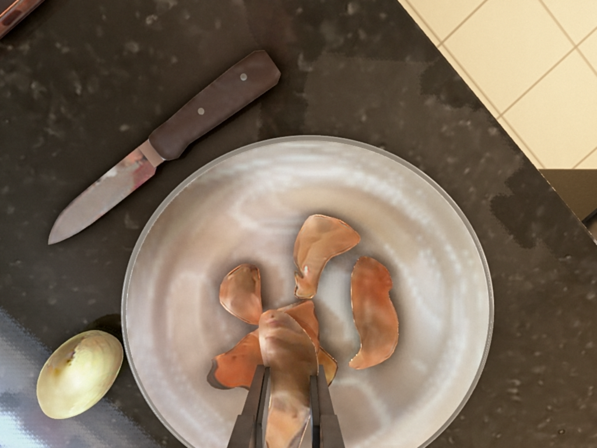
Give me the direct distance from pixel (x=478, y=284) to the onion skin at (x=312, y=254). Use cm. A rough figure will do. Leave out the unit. 10
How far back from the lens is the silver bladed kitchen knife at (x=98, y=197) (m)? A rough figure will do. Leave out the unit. 0.22
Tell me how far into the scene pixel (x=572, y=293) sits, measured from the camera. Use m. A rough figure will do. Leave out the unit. 0.24
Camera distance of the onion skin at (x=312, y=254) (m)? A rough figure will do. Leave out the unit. 0.21
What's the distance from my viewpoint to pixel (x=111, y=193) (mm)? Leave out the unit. 220
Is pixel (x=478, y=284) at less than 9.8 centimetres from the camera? Nope
